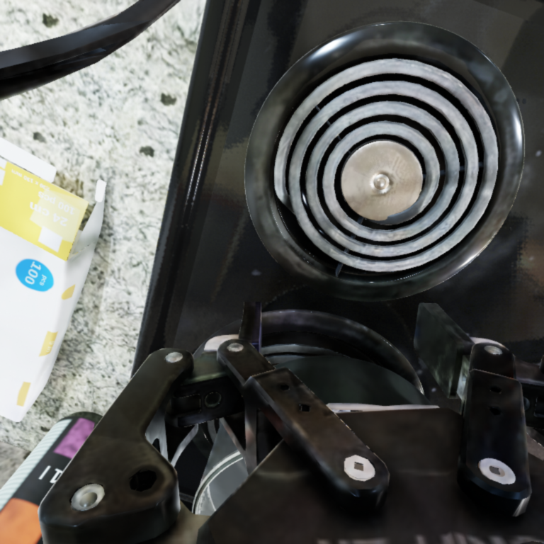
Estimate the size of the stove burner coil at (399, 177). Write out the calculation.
True span ≈ 14.3 cm
Opposite edges: (327, 79), (451, 248)
Span in pixels = √((451 − 327)² + (248 − 79)²) = 210 px
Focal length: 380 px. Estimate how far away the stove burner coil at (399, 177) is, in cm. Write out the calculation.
Distance from the camera = focal length × true span ÷ span in pixels = 380 × 14.3 ÷ 210 = 25.9 cm
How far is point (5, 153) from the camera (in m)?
0.33
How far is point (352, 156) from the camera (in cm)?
25.7
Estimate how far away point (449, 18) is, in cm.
22.9
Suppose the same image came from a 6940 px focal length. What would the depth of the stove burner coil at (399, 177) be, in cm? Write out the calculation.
Distance from the camera = focal length × true span ÷ span in pixels = 6940 × 14.3 ÷ 210 = 472.6 cm
